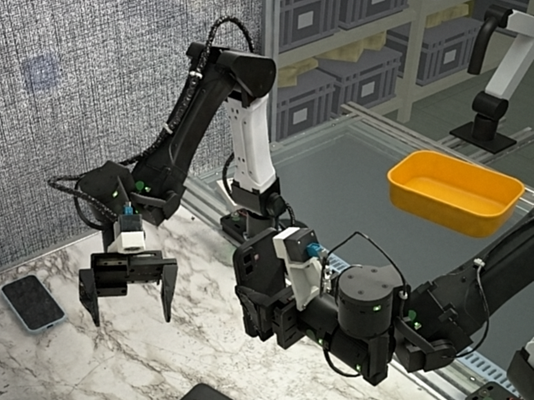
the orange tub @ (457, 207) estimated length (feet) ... 0.8
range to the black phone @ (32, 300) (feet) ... 4.3
